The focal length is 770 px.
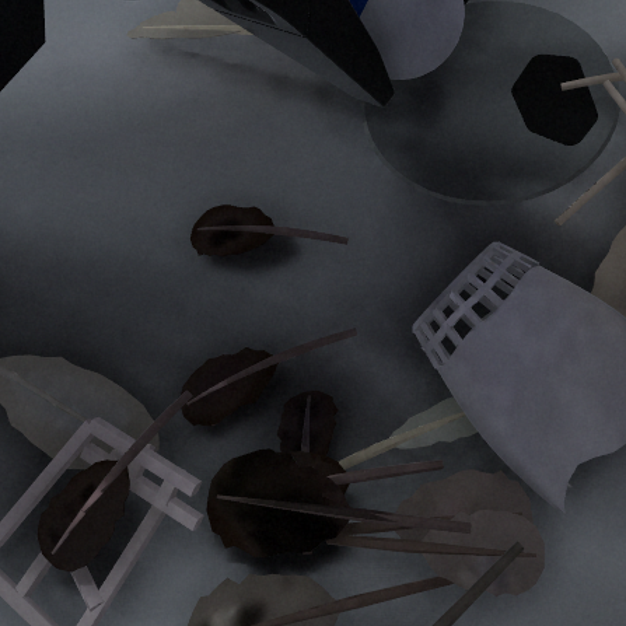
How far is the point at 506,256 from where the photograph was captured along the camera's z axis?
0.14 m

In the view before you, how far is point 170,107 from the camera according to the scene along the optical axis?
0.618 ft

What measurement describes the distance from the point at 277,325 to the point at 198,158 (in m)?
0.05

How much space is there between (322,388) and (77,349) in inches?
2.08

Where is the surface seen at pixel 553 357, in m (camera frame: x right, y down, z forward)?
(0.041, 0.007, 0.129)

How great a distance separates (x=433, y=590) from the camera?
0.433 ft

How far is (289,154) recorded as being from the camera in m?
0.17

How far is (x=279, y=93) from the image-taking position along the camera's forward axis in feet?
0.60

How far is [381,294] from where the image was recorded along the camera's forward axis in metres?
0.16

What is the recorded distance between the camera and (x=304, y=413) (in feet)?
0.47

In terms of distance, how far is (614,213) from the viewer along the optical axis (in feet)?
0.50

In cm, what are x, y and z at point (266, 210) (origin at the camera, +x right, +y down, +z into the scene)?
(-1.0, -2.3, 17.0)

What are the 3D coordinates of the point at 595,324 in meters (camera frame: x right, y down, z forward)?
(0.050, 0.002, 0.133)

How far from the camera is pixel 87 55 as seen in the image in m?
0.20
